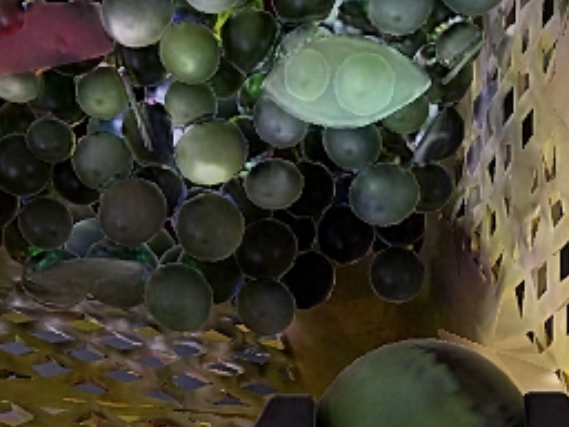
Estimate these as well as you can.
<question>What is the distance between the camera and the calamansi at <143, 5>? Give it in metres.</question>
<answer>About 0.400 m from the camera.</answer>
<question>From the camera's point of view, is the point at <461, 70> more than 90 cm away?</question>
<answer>nope</answer>
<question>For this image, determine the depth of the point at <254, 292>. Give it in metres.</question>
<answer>0.419 m, roughly.</answer>
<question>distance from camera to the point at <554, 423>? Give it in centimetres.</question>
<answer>Close to 11.2 cm.</answer>
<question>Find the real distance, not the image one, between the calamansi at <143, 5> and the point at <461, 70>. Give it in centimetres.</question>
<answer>Roughly 9.8 cm.</answer>
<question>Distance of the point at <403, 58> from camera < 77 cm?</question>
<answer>yep</answer>
